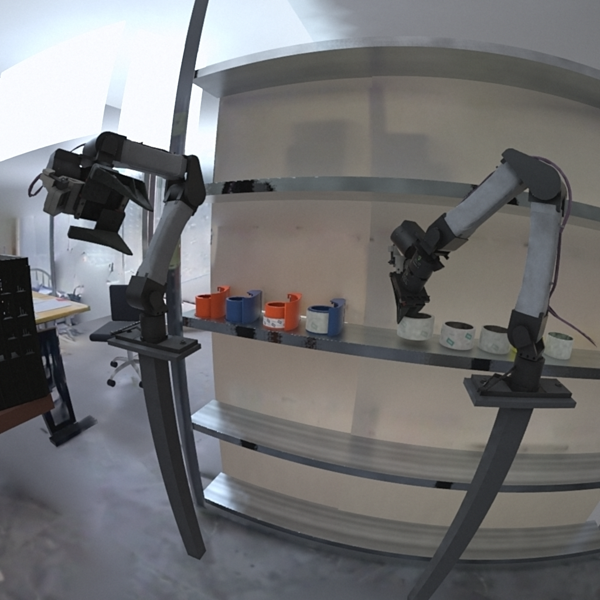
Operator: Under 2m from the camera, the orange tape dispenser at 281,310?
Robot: Yes
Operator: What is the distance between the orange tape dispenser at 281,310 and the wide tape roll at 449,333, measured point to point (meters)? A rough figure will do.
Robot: Straight line: 0.44m.
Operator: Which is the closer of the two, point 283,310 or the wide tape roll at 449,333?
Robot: Closer: the wide tape roll at 449,333
